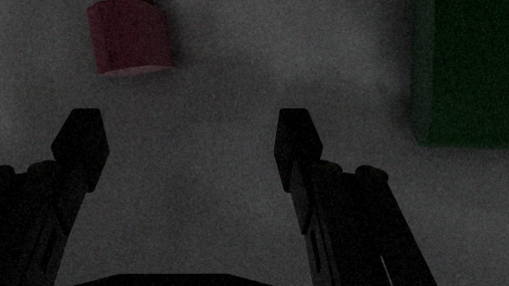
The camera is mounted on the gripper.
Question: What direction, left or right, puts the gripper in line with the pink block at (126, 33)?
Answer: left

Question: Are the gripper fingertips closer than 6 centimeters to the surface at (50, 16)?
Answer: Nope.

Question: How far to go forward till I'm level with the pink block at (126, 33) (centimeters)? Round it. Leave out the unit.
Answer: 5

